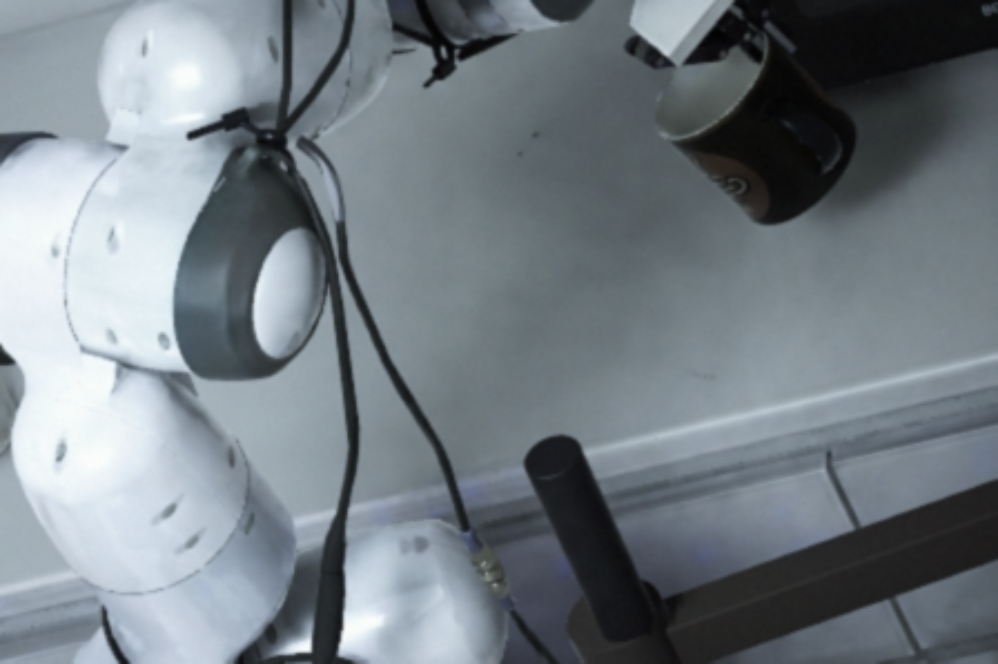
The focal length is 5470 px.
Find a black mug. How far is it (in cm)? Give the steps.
Pixel: (727, 108)
Endpoints: (705, 178), (808, 74)
Size in pixels = sqrt((808 - 705)**2 + (178 - 74)**2) = 146 px
True size ~ 8.8 cm
Depth = focal length * true size / size in pixels = 5470 * 8.8 / 146 = 329.7 cm
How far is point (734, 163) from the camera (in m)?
3.307
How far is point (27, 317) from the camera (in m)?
2.810
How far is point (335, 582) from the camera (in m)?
2.869
